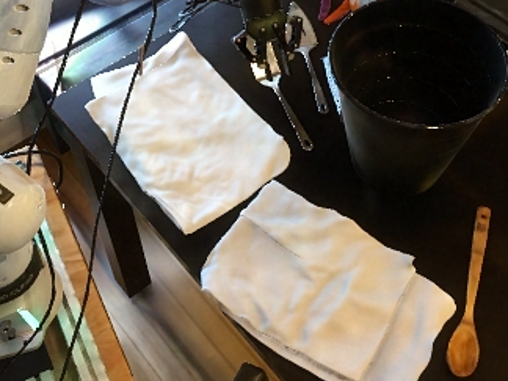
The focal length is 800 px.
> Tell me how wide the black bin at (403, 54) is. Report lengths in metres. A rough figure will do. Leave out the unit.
0.3
